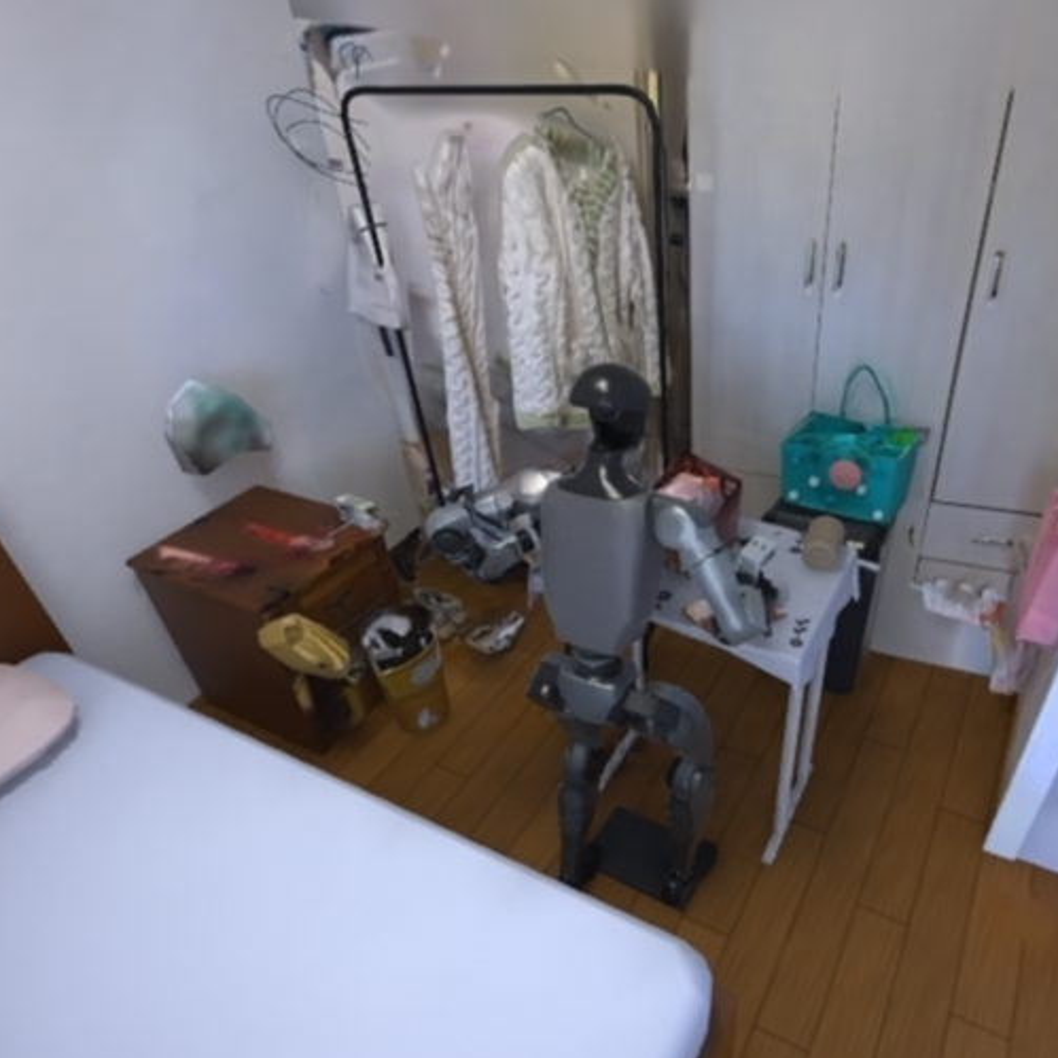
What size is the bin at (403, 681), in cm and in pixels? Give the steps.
Actual size ≈ 39.1 cm
Edges: (388, 608), (440, 727)
Apparent size = sqrt((440 - 388)^2 + (727 - 608)^2) = 130 px
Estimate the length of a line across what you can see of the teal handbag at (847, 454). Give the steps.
Actual size ≈ 35.6 cm
Edges: (808, 413), (899, 508)
Apparent size = sqrt((899 - 808)^2 + (508 - 413)^2) = 132 px
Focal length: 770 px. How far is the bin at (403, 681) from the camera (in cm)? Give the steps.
Distance from the camera = focal length * actual size / apparent size = 770 * 39.1 / 130 = 231.6 cm
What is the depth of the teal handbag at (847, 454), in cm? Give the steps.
Distance from the camera = focal length * actual size / apparent size = 770 * 35.6 / 132 = 207.7 cm
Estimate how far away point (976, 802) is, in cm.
205.3
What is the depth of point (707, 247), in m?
2.020
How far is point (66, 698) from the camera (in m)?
1.690
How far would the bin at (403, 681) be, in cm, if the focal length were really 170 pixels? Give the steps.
Distance from the camera = focal length * actual size / apparent size = 170 * 39.1 / 130 = 51.1 cm
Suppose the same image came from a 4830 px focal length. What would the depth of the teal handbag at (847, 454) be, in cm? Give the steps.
Distance from the camera = focal length * actual size / apparent size = 4830 * 35.6 / 132 = 1302.6 cm
